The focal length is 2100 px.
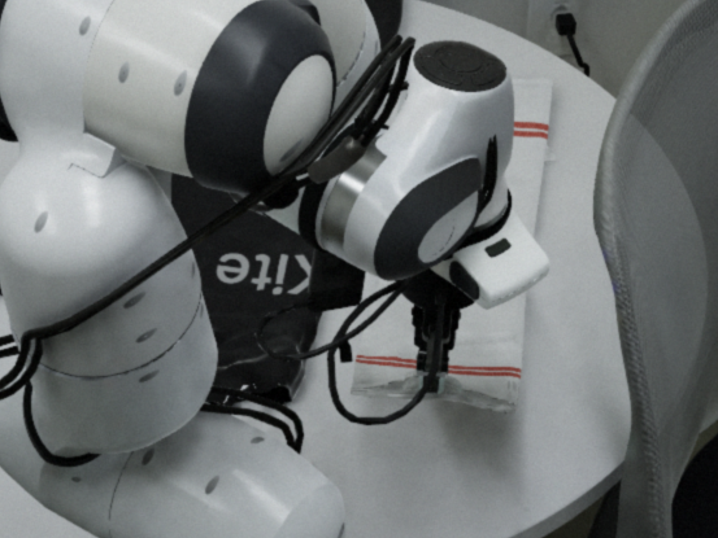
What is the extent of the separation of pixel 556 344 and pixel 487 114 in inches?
22.47

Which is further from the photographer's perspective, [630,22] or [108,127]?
[630,22]

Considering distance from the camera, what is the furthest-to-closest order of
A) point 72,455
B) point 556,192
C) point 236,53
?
point 556,192, point 72,455, point 236,53

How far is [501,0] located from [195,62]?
5.986 ft

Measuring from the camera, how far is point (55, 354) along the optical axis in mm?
1160

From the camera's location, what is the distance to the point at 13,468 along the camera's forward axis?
1357 millimetres

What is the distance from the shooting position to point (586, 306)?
6.766ft

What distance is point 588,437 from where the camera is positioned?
193.3 cm

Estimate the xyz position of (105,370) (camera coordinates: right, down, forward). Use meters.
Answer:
(-0.140, 0.056, 1.164)

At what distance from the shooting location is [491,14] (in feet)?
9.423

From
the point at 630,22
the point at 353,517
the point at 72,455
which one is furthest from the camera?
the point at 630,22

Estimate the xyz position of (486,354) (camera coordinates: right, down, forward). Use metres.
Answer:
(0.113, 0.076, 1.868)

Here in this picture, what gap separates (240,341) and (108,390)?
0.827 meters

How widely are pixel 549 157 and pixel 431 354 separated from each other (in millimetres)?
623

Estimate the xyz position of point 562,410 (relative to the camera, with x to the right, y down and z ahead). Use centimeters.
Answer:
(19.0, 13.2, 195.8)

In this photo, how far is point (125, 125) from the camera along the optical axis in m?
1.099

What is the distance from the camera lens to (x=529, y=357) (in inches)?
79.08

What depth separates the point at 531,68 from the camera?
2347 mm

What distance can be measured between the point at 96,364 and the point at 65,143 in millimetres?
126

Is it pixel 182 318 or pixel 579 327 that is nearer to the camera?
pixel 182 318

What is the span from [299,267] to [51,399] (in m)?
0.879

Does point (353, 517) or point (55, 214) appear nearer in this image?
point (55, 214)

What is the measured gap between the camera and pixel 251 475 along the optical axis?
128.6 centimetres
